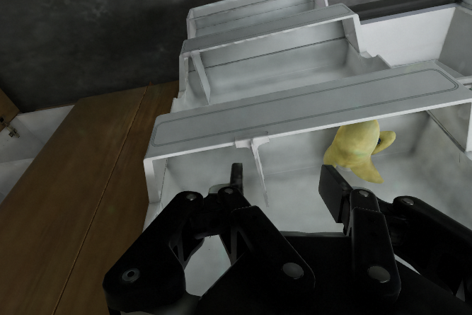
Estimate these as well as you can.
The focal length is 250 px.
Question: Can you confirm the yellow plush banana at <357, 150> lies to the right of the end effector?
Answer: Yes.

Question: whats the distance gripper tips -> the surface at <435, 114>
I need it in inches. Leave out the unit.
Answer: 12.4

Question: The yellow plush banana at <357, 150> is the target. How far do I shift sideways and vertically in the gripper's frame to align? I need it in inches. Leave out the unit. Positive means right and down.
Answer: (5.1, 1.6)

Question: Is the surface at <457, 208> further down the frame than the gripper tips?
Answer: Yes.

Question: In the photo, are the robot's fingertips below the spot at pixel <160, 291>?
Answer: No.

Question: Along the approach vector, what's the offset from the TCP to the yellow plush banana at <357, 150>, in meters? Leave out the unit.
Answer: 0.158

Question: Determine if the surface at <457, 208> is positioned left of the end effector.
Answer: No.

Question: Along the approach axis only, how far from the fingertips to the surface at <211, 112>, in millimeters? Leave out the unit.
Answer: 182

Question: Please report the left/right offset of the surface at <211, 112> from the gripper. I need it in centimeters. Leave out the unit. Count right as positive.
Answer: -6.7

